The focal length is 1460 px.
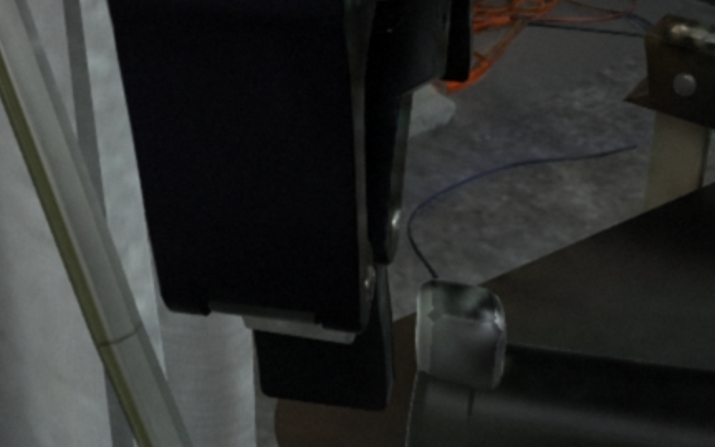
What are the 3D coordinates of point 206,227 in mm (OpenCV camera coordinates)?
(-19, 1, 182)

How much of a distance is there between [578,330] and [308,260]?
22.7 cm

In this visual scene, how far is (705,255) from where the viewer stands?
427 mm

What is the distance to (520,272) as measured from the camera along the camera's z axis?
42.0 centimetres

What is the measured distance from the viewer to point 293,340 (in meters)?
0.233

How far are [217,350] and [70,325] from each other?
0.645 feet

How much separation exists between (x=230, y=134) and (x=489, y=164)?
6.929ft

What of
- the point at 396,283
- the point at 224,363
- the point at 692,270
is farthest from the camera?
the point at 396,283

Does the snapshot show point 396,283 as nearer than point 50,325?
No

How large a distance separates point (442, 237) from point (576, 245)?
5.496ft

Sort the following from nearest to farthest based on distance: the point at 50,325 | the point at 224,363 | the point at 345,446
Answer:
the point at 345,446
the point at 50,325
the point at 224,363

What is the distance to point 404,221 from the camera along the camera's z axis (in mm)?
2139

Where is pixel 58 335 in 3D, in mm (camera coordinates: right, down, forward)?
(-125, 47, 609)

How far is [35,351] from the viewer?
625mm

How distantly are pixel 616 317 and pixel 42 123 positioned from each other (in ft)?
0.997

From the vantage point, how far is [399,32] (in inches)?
7.87

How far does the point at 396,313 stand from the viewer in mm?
1957

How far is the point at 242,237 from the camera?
0.181 m

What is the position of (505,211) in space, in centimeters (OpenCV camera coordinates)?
(22.0, -1.8, 216.4)

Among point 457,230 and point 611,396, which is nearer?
point 611,396

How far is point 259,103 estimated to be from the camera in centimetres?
16.7

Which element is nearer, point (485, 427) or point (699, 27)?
point (485, 427)
